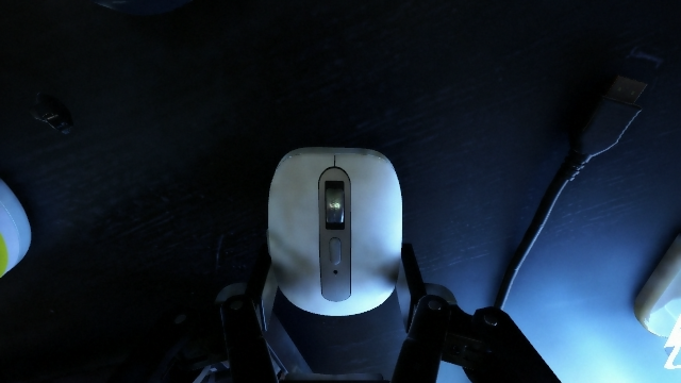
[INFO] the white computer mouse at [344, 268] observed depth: 13.6 centimetres
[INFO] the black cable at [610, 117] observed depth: 13.8 centimetres
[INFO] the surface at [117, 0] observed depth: 9.4 centimetres
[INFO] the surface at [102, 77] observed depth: 14.3 centimetres
